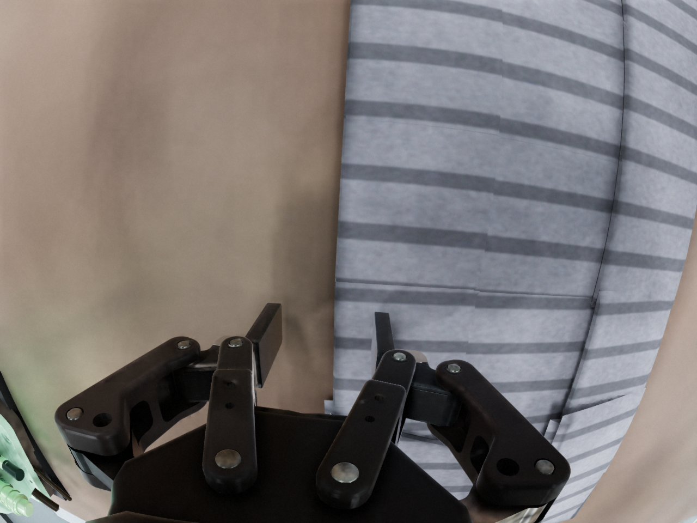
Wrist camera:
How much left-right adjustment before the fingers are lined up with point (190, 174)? Estimate: 0.067 m to the left.
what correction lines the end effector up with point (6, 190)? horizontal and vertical Translate 0.234 m to the left and 0.078 m up.
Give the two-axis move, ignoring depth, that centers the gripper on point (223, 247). Just 0.052 m to the left and 0.036 m up.
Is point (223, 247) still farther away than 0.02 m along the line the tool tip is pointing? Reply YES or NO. NO
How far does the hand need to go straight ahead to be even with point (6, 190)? 0.010 m in the pointing direction.
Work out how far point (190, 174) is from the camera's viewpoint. The depth is 0.156 m.
